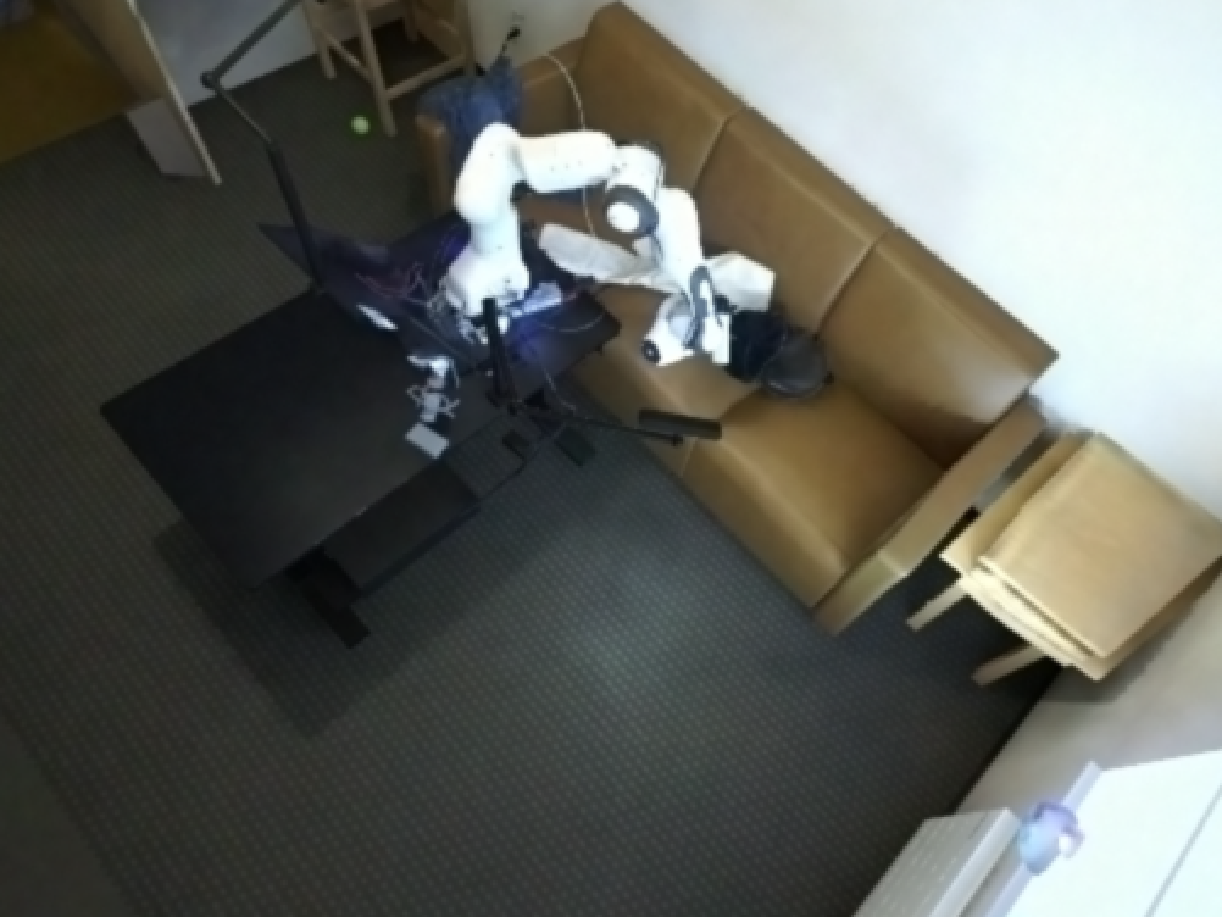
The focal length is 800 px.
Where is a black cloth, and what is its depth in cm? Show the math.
Position in the image: (752, 342)
Edge pixels: (727, 372), (773, 312)
Size in the image = √((773 - 727)² + (372 - 312)²) = 76 px
Physical size ≈ 23.6 cm
Depth = focal length · physical size / size in the image = 800 · 23.6 / 76 = 248.4 cm
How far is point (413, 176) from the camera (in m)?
3.165
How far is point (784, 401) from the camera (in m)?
2.414
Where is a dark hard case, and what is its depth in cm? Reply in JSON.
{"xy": [798, 354], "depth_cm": 242.1}
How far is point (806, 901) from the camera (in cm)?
220.5
